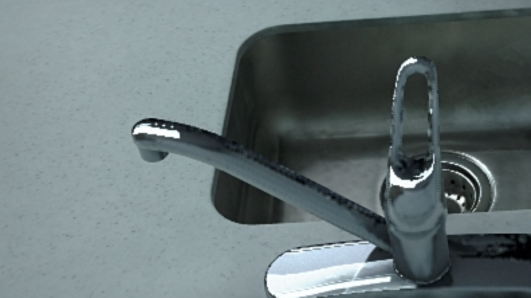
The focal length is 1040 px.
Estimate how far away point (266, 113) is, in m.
1.146
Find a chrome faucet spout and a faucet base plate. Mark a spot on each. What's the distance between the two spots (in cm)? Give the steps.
Chrome faucet spout: pixel (346, 211), depth: about 78.2 cm
Faucet base plate: pixel (318, 286), depth: about 81.0 cm
Difference in the image plane: about 6.5 cm
Depth difference = 81.0 - 78.2 = 2.8 cm
Distance = sqrt(difference in the image plane^2 + depth difference^2) = sqrt(6.5^2 + 2.8^2) = 7.1 cm
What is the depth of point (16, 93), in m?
1.025
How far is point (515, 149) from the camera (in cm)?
112.2
